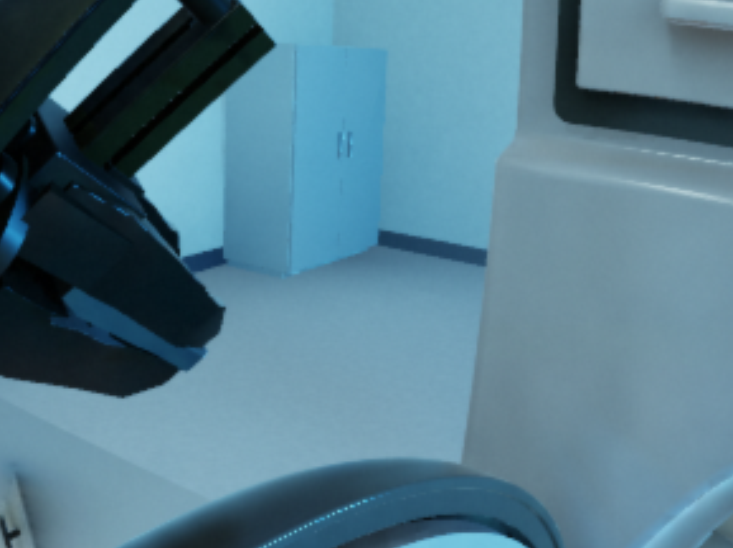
Let me know whether the washing machine soap drawer located at (713, 13) is farther from the camera than 10 cm. Reply YES or NO. Answer: YES
I'm wondering how far the washing machine soap drawer located at (713, 13) is from the spot at pixel (402, 518). Answer: 14.7 cm
Estimate the true distance between the spot at pixel (571, 531) and the spot at pixel (569, 384). Answer: 4.9 cm
Estimate how far from the lens the spot at pixel (402, 518) is. Answer: 14.1 cm
